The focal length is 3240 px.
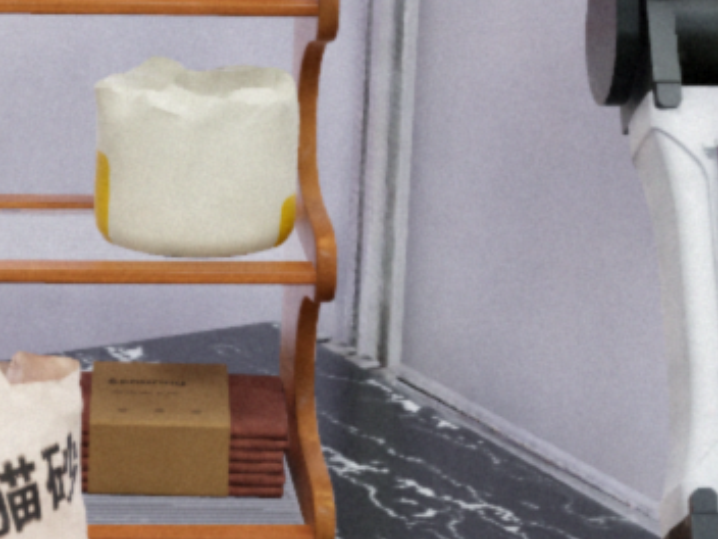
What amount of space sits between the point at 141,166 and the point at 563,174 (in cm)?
39.1

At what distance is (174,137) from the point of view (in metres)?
1.723

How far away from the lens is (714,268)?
4.600 feet

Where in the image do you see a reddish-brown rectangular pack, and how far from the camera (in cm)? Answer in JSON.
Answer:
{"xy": [180, 437], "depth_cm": 177.7}

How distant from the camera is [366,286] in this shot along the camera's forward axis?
2.180 metres

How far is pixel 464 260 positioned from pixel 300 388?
345mm

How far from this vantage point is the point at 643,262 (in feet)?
6.488

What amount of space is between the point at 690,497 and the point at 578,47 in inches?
26.93

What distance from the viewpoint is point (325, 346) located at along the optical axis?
2.152 meters

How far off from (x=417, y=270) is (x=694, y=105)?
782mm

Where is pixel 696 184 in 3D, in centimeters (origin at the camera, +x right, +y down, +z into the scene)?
(14.6, -3.7, 141.5)

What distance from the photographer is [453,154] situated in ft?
7.024

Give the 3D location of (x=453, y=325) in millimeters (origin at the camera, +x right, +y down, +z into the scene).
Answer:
(63, 37, 2166)

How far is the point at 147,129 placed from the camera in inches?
67.91

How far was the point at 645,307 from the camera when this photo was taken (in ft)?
6.500
